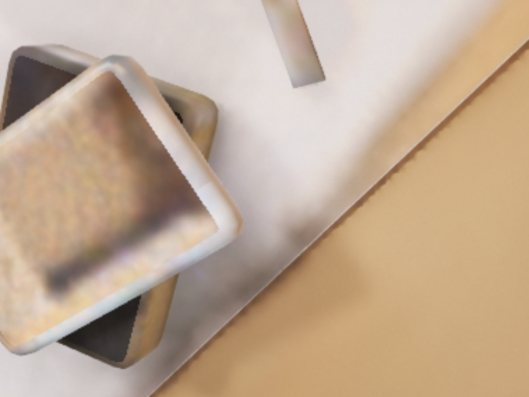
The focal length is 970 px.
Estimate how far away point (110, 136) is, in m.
0.246
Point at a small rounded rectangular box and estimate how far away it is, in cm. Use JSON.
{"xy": [64, 242], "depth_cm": 25.9}
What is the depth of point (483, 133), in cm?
24.3
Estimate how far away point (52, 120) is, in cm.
25.1
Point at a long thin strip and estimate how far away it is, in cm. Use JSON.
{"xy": [297, 70], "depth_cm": 25.3}
